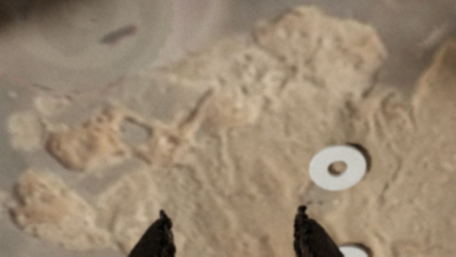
[request] Based on this wrist cam shot, is the white washer at (325,176) left of where the TCP is now? Format: JSON
[reply] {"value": false}
[request] Robot, how far forward along the gripper's axis is the white washer at (325,176) from your fingertips? (in inches) Format: JSON
[reply] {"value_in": 2.6}
